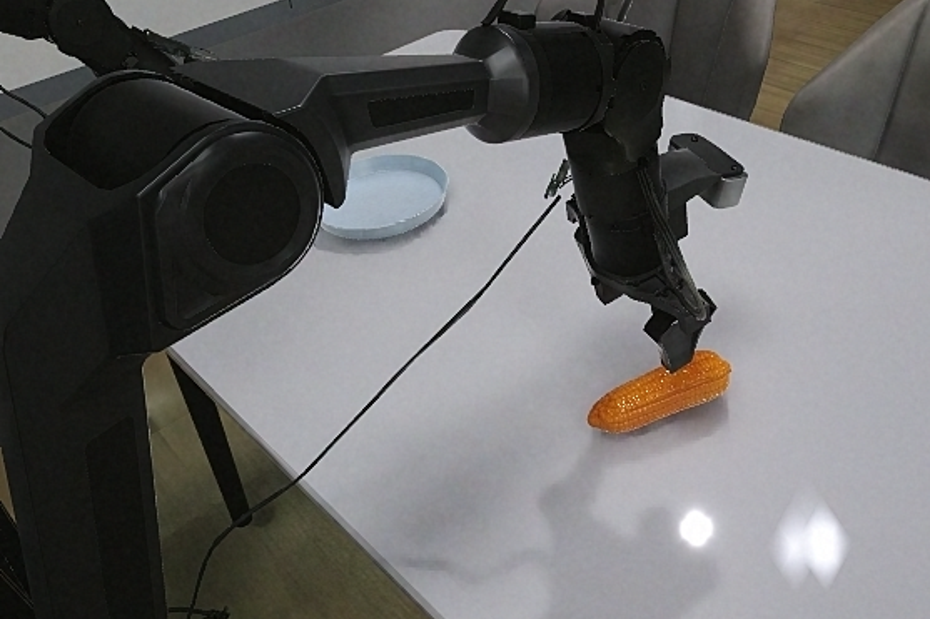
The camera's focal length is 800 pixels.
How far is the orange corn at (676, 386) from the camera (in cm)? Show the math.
Real size ≈ 13.1 cm
Opposite edges: (590, 425), (729, 363)
Apparent size = √((729 − 590)² + (425 − 363)²) = 152 px
Depth = focal length × real size / apparent size = 800 × 13.1 / 152 = 68.9 cm
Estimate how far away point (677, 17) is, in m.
1.434
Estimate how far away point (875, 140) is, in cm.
112.3
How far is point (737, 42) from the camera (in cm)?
129.4
